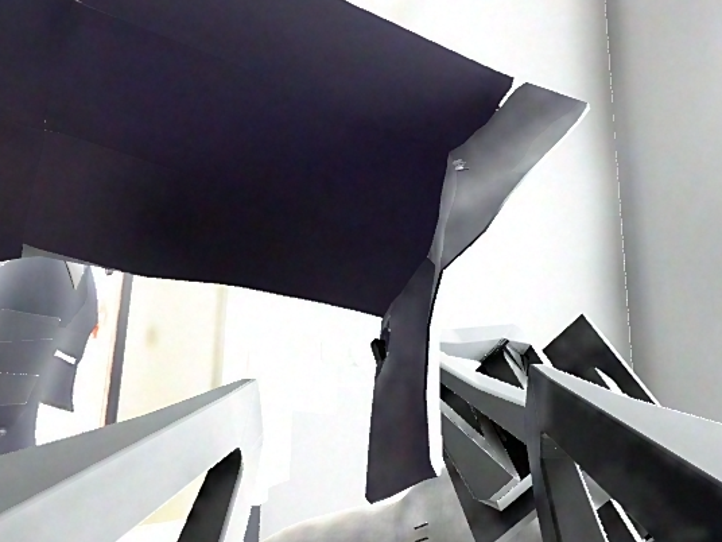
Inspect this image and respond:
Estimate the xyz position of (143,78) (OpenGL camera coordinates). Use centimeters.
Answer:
(-6.9, 6.1, -20.8)

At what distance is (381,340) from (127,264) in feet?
0.32

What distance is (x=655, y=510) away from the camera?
0.06 m

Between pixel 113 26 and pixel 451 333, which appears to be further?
pixel 451 333

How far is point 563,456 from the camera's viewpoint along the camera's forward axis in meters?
0.10

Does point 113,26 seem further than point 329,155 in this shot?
No

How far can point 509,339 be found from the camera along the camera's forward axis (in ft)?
0.88

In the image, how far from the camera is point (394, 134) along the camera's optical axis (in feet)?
0.75

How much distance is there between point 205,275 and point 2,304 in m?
0.49

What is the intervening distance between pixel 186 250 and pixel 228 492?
5.73 inches

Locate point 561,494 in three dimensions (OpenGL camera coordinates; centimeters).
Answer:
(3.3, -3.6, -9.7)

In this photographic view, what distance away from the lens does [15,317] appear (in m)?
0.67

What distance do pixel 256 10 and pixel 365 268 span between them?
0.10 meters

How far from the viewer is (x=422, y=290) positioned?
0.24 metres

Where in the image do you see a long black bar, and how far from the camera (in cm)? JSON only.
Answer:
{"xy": [117, 324], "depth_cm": 109.8}

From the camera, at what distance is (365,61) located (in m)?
0.22

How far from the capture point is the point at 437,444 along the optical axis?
133 mm

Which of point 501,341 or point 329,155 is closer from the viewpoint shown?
point 329,155
